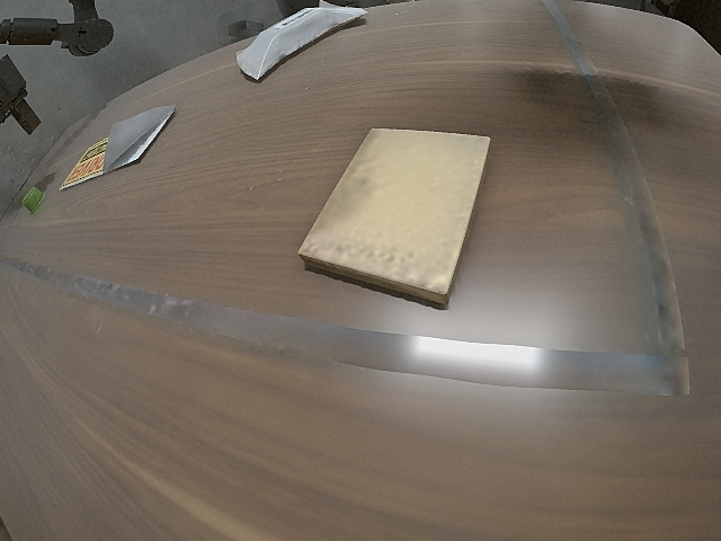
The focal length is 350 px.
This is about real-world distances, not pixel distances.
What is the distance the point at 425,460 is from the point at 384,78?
0.275 m

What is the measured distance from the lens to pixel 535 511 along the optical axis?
9.3cm

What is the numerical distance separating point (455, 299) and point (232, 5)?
1.894 meters

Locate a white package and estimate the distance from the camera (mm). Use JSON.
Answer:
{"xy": [312, 27], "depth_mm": 344}

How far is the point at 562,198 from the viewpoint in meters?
0.156

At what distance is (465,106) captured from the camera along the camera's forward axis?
0.213 m

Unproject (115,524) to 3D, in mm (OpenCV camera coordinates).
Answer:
(-141, 146, 125)

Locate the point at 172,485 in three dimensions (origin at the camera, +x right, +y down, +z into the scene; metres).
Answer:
(-0.094, 0.108, 0.133)

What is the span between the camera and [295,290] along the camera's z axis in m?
0.172

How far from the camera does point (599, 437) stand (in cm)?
9.8

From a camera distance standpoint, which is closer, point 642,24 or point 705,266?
point 705,266

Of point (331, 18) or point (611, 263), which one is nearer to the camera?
point (611, 263)

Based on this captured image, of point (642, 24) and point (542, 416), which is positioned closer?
point (542, 416)

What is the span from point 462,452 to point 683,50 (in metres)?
0.438

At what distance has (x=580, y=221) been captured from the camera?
14.6 centimetres

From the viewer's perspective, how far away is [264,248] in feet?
0.636

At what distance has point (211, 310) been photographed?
0.596 feet

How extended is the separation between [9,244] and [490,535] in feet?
2.721
